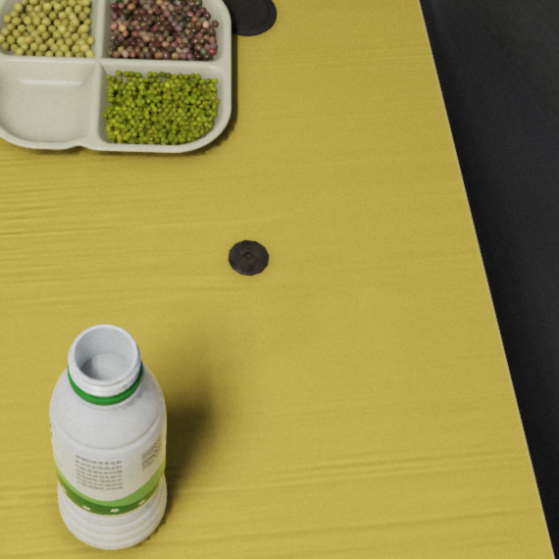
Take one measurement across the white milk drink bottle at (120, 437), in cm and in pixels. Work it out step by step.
True size ~ 5.9 cm
Endpoints: (50, 437), (165, 437)
Size in pixels = 165 - 50 = 115 px
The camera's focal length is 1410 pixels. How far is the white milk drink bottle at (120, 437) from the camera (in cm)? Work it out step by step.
Distance = focal length * true size / size in pixels = 1410 * 5.9 / 115 = 72.3 cm
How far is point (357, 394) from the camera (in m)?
0.891
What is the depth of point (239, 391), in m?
0.886
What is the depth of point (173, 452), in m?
0.862
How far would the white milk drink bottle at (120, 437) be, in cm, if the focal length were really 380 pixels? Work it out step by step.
Distance = focal length * true size / size in pixels = 380 * 5.9 / 115 = 19.5 cm
